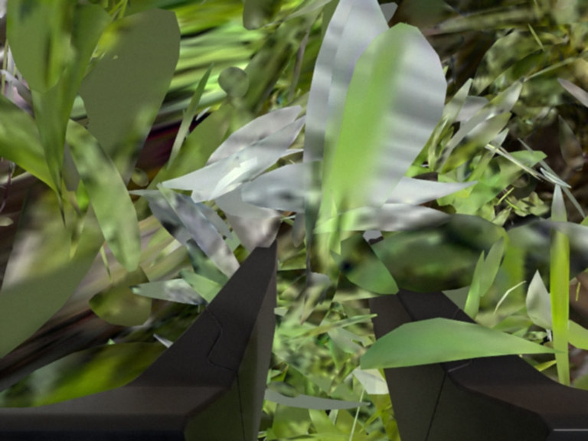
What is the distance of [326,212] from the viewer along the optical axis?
84 millimetres

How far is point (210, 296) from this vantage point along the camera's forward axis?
107 millimetres

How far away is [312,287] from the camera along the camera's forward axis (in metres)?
0.093

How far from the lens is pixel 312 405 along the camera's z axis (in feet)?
0.384

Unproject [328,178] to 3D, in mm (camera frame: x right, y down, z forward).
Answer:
(7, -8, 84)

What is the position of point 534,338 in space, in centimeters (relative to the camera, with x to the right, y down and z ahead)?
(8.3, 4.1, 15.4)

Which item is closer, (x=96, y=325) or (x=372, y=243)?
(x=372, y=243)

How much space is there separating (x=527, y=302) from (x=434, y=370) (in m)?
0.036

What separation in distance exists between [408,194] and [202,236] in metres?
0.048

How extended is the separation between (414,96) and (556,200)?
4.6cm

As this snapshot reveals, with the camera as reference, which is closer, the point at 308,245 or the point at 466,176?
the point at 308,245

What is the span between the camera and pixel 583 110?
0.156 meters

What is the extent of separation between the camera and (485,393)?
62 mm

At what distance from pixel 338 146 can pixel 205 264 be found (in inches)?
1.94

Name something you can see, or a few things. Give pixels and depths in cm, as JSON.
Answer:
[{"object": "green weed", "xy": [363, 60], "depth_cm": 7.8}]

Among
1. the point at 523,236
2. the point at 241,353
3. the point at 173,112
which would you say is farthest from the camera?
the point at 173,112

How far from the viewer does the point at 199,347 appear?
0.252 feet

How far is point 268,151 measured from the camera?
0.088 m
